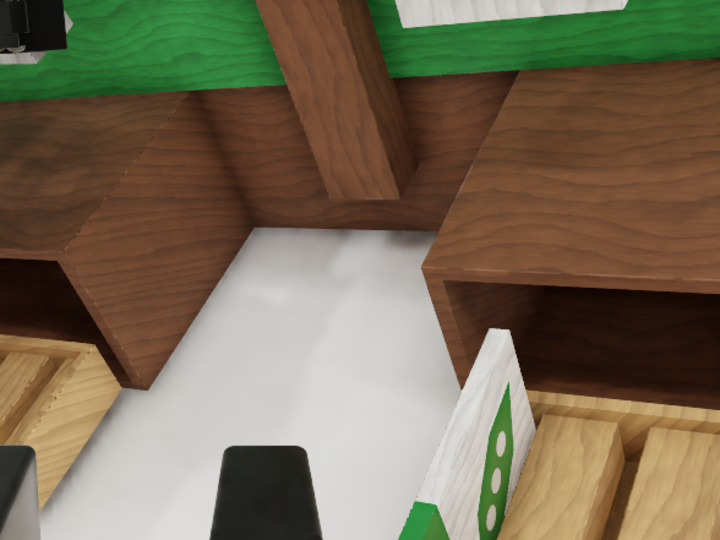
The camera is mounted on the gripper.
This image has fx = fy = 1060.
Prompt: In camera terms, does the TCP go up or down to point at the spot at pixel <682, 118>?
Response: up

Prompt: how much further forward from the gripper tips to the spot at pixel <682, 118>
Report lengths in millimeters.
Response: 185 mm

Prompt: How far is it from the fingertips to the spot at pixel <626, 377>, in millimeters?
Response: 227 mm

